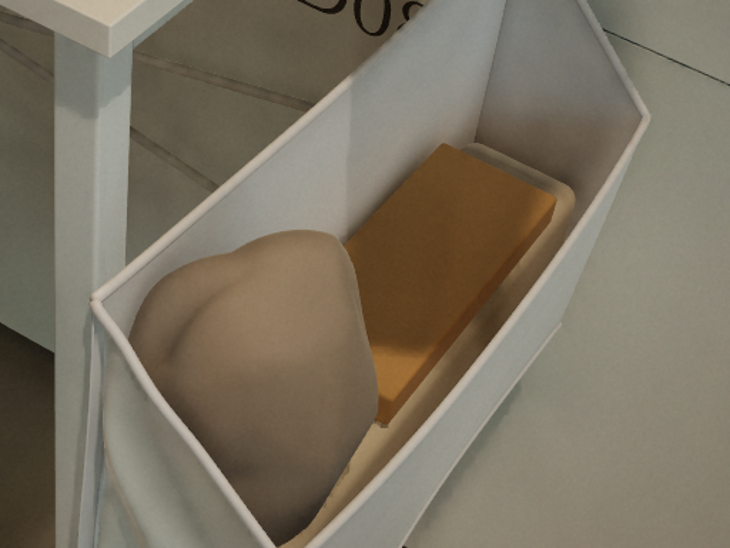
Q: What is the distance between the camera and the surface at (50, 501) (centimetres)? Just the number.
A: 140.1
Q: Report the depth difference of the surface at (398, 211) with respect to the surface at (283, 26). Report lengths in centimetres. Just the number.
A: -19.6
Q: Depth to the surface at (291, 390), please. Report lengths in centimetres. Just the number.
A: 72.0
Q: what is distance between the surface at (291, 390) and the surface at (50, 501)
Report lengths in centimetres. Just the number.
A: 72.5
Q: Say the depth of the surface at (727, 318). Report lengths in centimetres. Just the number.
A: 108.1
